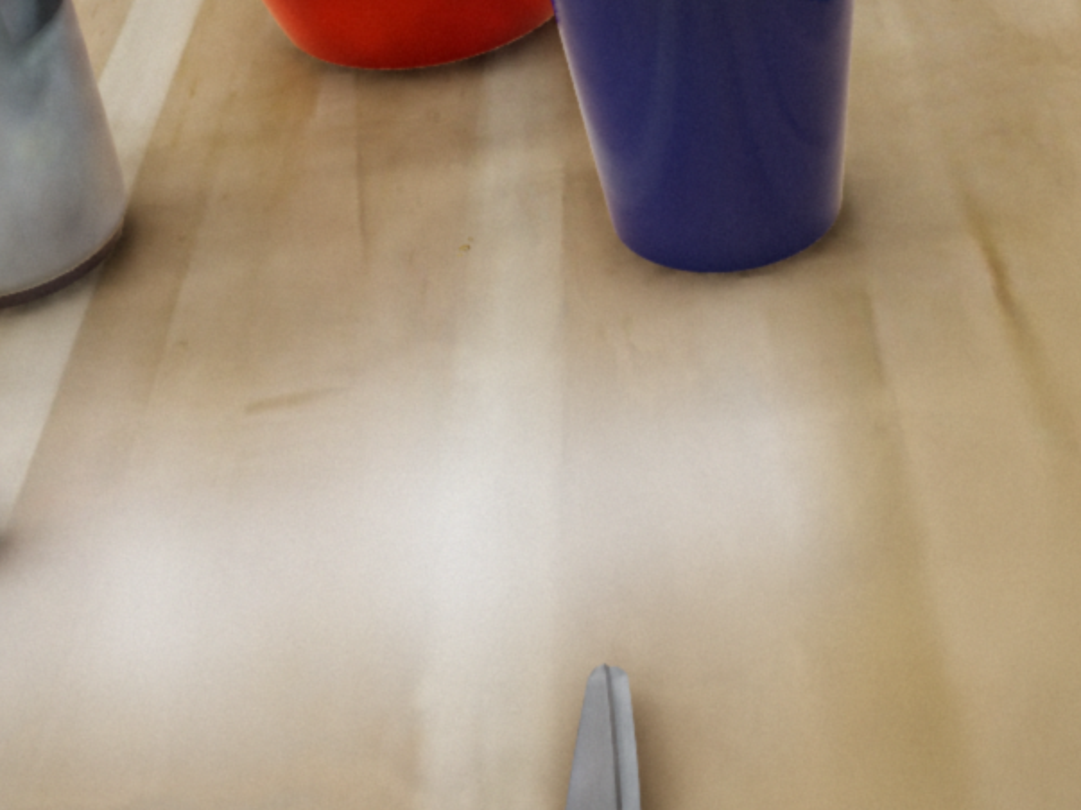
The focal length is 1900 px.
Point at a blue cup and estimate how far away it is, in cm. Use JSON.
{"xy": [709, 138], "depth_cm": 46.2}
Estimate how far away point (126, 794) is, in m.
0.38
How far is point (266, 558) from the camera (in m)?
0.43
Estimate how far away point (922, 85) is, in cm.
55.4
